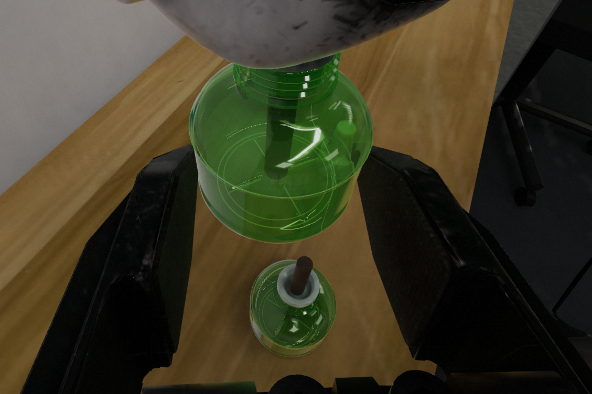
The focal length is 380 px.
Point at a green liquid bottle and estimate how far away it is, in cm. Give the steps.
Pixel: (276, 132)
Opposite edges: (196, 159), (372, 141)
Size in pixels = sqrt((372 - 196)^2 + (159 - 141)^2) = 177 px
Real size ≈ 4.0 cm
Depth = focal length * real size / size in pixels = 380 * 4.0 / 177 = 8.6 cm
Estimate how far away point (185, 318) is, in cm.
21.5
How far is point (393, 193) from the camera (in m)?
0.08
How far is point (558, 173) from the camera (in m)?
1.13
